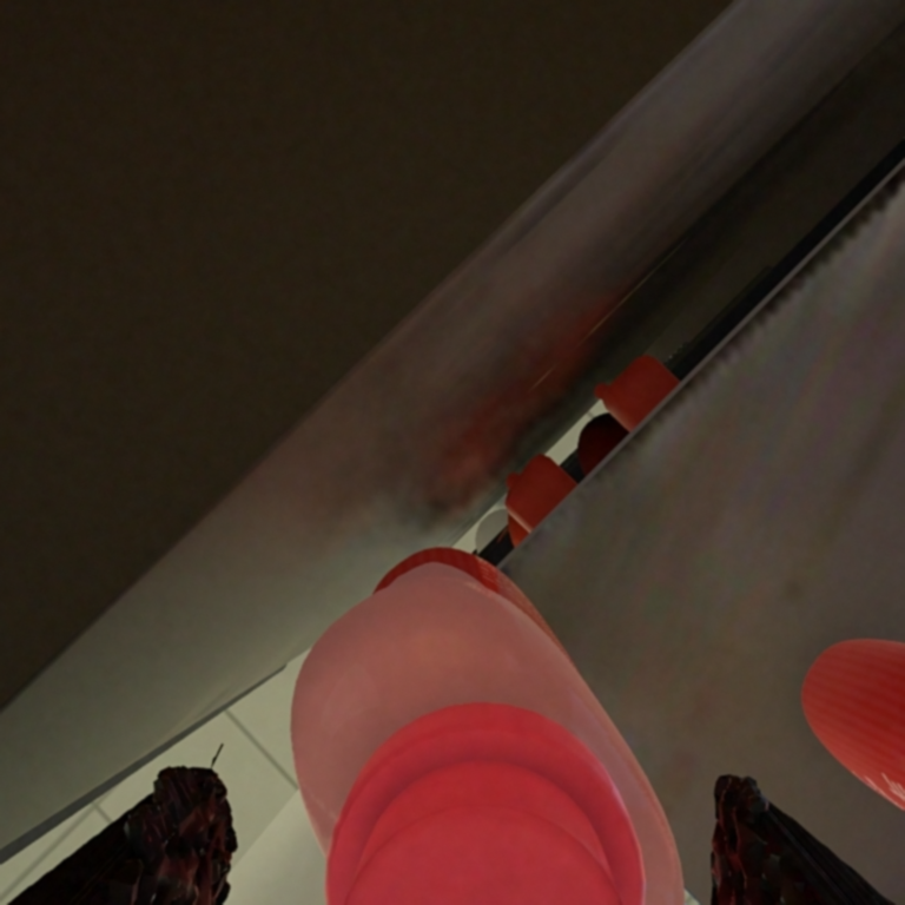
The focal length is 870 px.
To center on pixel (515, 497), the arm must translate right.
The fingertips would come level with pixel (515, 497) after a forward move of 0.253 metres.
Measured from the fingertips, pixel (368, 765) is 0.015 metres away.
